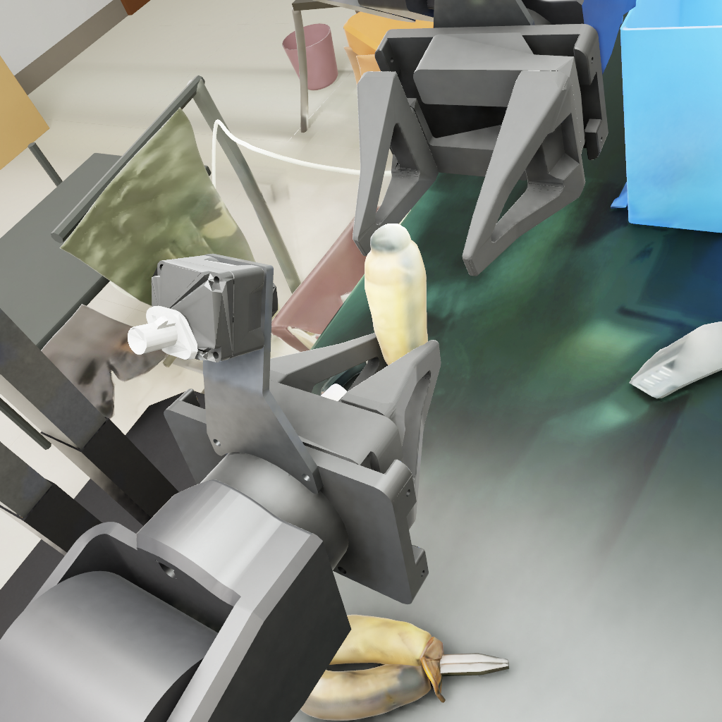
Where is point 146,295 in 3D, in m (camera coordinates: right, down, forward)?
(-0.366, -0.112, 1.154)

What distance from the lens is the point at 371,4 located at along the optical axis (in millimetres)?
528

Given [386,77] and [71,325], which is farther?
[71,325]

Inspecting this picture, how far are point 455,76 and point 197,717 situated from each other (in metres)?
0.26

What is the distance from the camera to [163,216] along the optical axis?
3.772ft

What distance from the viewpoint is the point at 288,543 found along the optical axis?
0.20 meters

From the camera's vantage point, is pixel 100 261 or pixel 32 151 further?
pixel 32 151

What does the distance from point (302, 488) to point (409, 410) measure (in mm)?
80

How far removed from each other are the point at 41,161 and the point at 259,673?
1894 mm

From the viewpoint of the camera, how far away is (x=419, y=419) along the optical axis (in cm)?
28.9

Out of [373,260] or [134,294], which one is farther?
[134,294]

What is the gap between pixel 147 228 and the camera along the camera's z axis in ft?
3.77

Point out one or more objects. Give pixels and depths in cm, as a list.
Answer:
- camouflage cloth (123,225): 107.0 cm
- yellowish rounded cylinder (385,270): 27.4 cm
- slender furniture leg (299,26): 199.5 cm
- small grey angular block (661,378): 49.3 cm
- white cable (246,144): 107.2 cm

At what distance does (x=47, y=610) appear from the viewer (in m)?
0.20

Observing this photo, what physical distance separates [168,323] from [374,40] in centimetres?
154.6

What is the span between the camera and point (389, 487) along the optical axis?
0.690 feet

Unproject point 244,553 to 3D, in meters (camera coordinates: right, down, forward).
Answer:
(-0.035, 0.057, 0.202)

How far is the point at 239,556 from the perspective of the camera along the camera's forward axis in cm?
20.1
